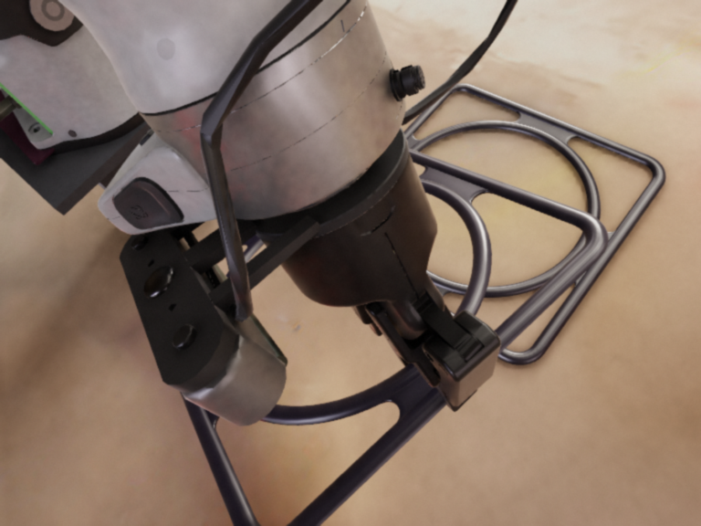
[request] From this vantage point, how far off is point (x=324, y=167)?
[reply] Looks like 151 millimetres.
[request] which one is more distant point (x=698, y=2) or point (x=416, y=256)
[reply] Point (x=698, y=2) sits farther back.
[request] Which is further off, point (x=355, y=247) or point (x=685, y=275)?
[reply] Point (x=685, y=275) is more distant.
[request] How far from point (x=416, y=256) is point (x=698, y=2)?
[reply] It comes to 815 millimetres.
[request] Point (x=685, y=275) is how far from point (x=45, y=130)?
[reply] About 695 millimetres.
[request] Of point (x=444, y=250) and point (x=45, y=130), which one is farther from the camera?
[reply] Looks like point (x=444, y=250).
